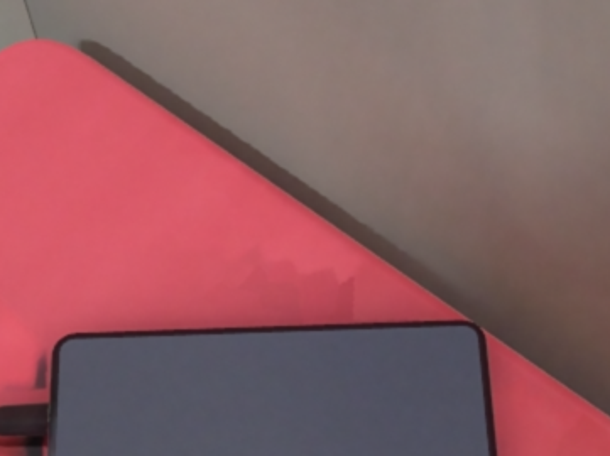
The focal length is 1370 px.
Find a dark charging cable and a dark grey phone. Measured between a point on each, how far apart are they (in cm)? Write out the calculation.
Dark charging cable: at (4, 424), depth ≈ 47.9 cm
Dark grey phone: at (171, 443), depth ≈ 47.5 cm
Gap in the image plane ≈ 5.9 cm
Depth gap = 47.9 - 47.5 = 0.4 cm
Straight-line distance = √(gap in the image plane² + depth gap²) = √(5.9² + 0.4²) = 5.9 cm
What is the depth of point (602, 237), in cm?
44.3
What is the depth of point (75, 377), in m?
0.48
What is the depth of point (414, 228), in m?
0.53
